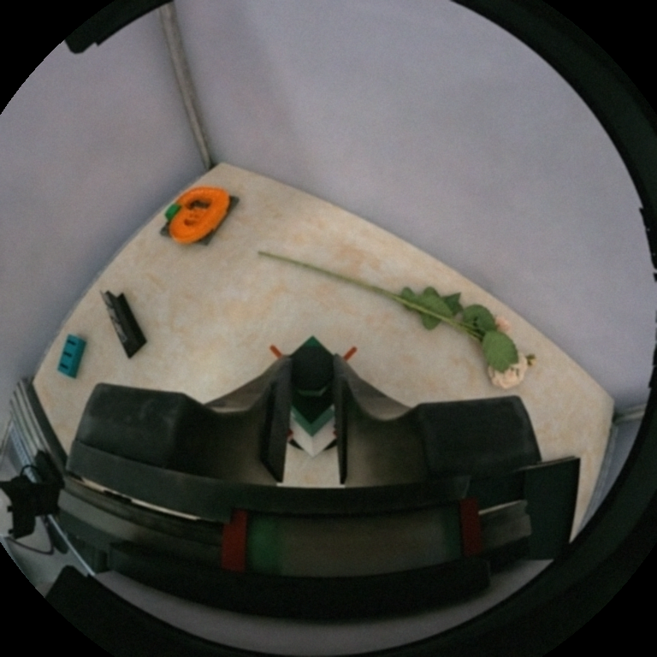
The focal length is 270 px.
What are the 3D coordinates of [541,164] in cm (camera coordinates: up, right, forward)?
(19.2, 25.0, 20.5)

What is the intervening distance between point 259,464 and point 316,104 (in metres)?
0.45

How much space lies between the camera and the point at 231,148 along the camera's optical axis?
495 millimetres

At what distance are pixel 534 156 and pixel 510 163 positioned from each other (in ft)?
0.11

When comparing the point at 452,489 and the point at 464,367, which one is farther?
the point at 464,367

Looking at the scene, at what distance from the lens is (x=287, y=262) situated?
43.7 centimetres

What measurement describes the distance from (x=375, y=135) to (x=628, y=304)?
0.46m

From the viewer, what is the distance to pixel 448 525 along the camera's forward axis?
2.5cm

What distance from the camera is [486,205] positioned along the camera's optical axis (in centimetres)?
30.5

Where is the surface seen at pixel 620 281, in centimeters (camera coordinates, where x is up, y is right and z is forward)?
(6.8, 41.6, 21.6)

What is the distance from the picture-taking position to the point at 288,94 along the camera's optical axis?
31.4cm

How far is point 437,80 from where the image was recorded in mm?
199

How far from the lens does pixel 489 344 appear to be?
349 millimetres

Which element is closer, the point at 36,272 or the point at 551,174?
the point at 551,174

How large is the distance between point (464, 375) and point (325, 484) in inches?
10.17

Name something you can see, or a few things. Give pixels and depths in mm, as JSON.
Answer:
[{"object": "teal slotted block", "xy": [77, 349], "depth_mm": 347}, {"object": "black stand", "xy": [134, 332], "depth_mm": 377}]

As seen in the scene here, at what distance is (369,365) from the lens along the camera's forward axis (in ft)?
1.24

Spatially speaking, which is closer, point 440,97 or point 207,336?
point 440,97
